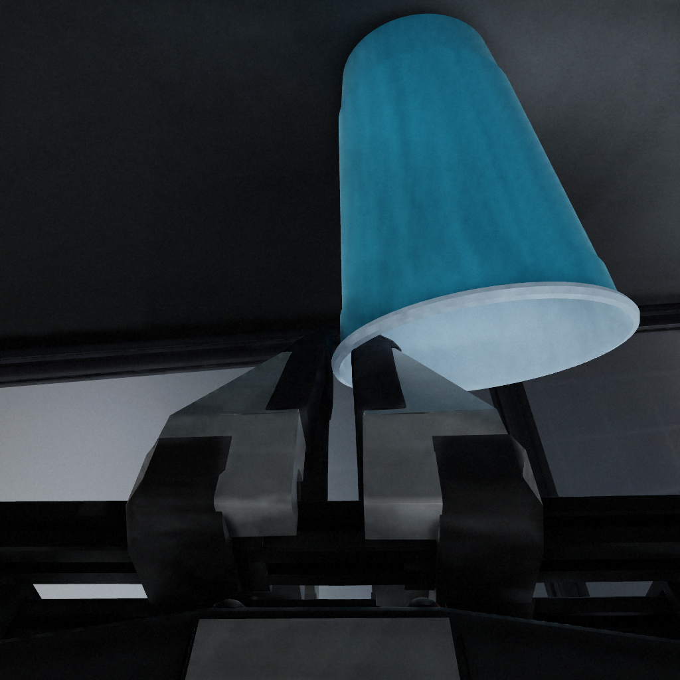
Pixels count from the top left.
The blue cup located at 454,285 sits 12.6 cm from the camera.
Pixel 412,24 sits 17.5 cm from the camera.
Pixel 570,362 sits 18.0 cm from the camera.
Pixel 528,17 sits 19.0 cm from the camera.
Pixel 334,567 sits 8.6 cm from the camera.
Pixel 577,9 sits 19.0 cm from the camera.
